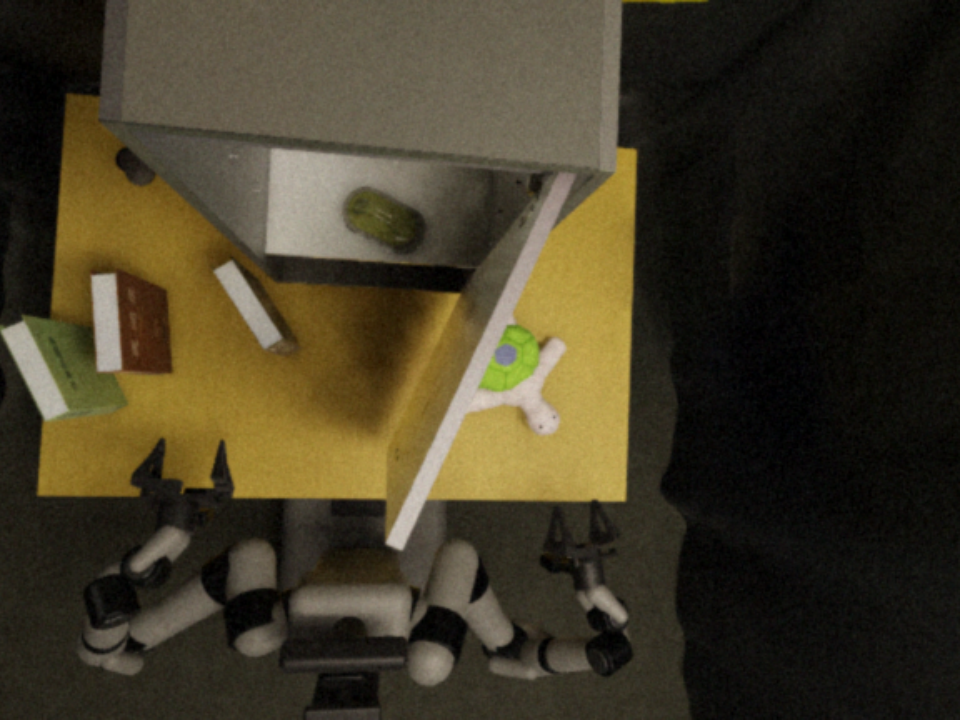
> width of the green scrubber at (395,225)?
A) 0.06 meters B) 0.08 meters
B
> What distance is there between the green scrubber at (395,225) and the brown book at (135,342)?
A) 0.51 meters B) 3.19 meters C) 1.74 meters D) 0.94 meters
A
> What distance separates the green scrubber at (395,225) from the camera?
A) 0.64 meters B) 0.37 meters C) 1.11 meters
C
> What's the span of the green scrubber at (395,225) along its longest direction?
A) 0.14 meters B) 0.07 meters C) 0.27 meters
A
> Compare the depth of the brown book at (135,342) and the grey cabinet at (244,122). Which is farther?
A) the brown book B) the grey cabinet
A
> Estimate the distance from the camera to the green book at (64,395).
A) 0.53 meters B) 1.13 meters C) 2.40 meters D) 0.25 meters
B
